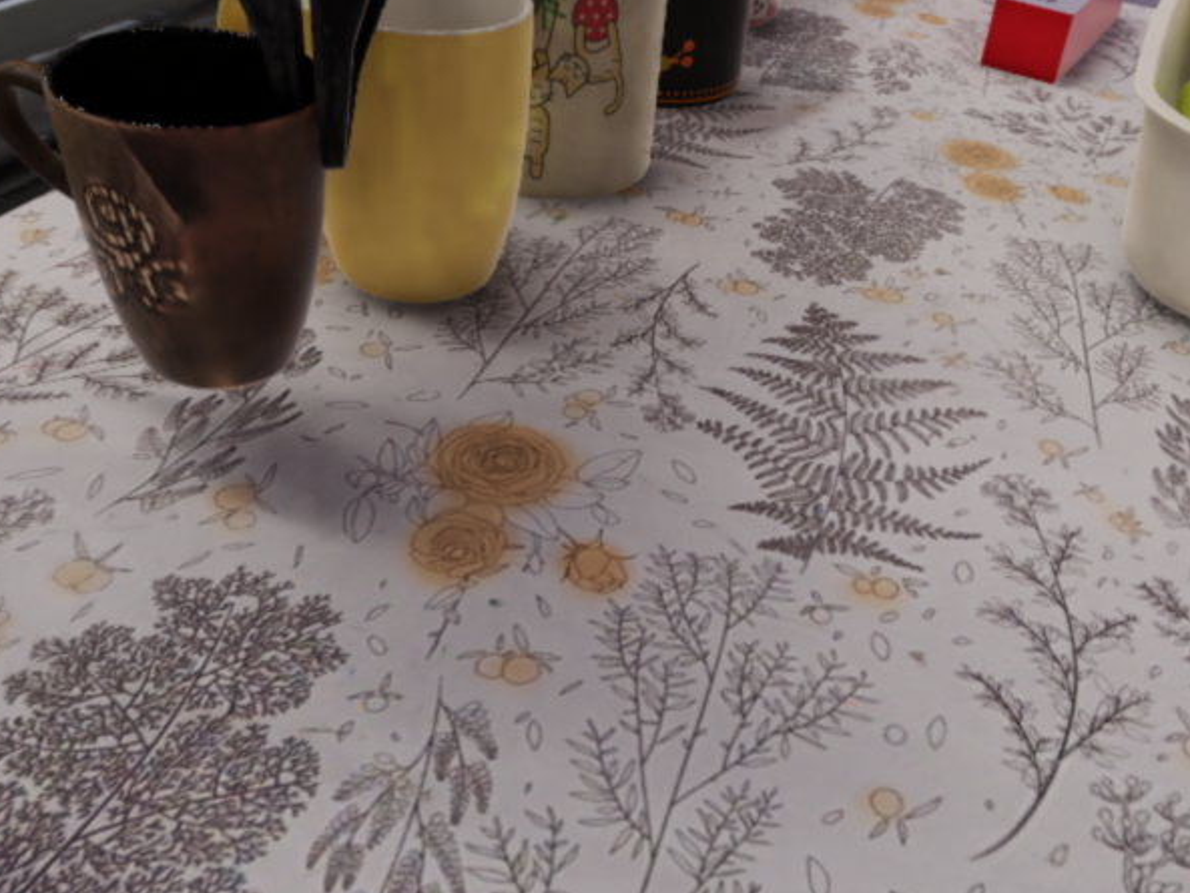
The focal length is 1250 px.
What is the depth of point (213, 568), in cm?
33.8
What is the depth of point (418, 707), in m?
0.31
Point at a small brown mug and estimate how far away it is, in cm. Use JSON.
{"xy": [137, 135], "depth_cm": 29.9}
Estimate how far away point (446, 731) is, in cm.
30.3
